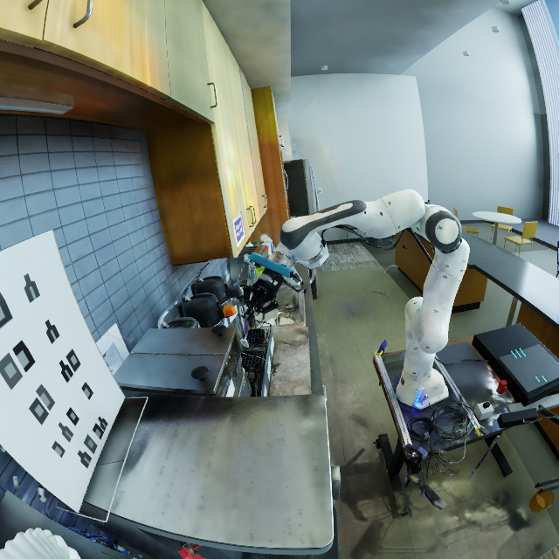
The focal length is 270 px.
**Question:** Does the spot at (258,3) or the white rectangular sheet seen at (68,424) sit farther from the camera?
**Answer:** Of the spot at (258,3) and the white rectangular sheet seen at (68,424), the more remote from the camera is the spot at (258,3).

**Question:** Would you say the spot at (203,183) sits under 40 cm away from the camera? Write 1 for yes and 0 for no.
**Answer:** 0

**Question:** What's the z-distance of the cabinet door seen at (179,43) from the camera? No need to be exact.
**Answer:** The distance between the lens and the cabinet door seen at (179,43) is 53 cm.

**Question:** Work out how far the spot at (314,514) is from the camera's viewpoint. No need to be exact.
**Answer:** The range from the camera to the spot at (314,514) is 19 cm.

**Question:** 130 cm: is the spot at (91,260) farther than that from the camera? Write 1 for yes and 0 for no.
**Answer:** 0

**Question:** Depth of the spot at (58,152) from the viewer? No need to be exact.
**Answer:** The spot at (58,152) appears at a camera distance of 48 cm.

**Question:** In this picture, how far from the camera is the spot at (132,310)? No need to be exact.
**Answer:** The spot at (132,310) is at a depth of 81 cm.

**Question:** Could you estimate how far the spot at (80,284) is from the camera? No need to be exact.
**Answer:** The camera is separated from the spot at (80,284) by 58 cm.

